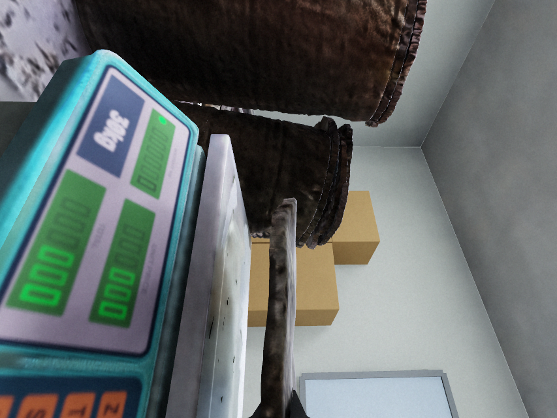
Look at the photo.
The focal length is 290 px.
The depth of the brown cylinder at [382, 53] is 0.320 metres.
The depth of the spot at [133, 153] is 0.200 metres.
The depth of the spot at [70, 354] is 0.139 metres.
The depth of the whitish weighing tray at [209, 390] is 0.198 metres.
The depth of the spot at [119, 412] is 0.149 metres.
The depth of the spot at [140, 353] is 0.167 metres.
